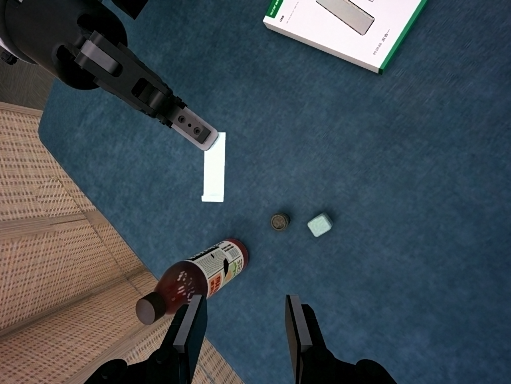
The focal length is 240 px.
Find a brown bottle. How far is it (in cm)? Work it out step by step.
Location: (205, 270)
Edge pixels: (192, 256), (211, 295)
Size in the image = √((211 − 192)² + (295 − 256)²) = 43 px
Real size ≈ 6.0 cm
Distance from the camera = focal length × real size / size in the image = 240 × 6.0 / 43 = 33.5 cm
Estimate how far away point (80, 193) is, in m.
1.024
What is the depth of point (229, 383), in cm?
106.5
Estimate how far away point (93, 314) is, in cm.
105.7
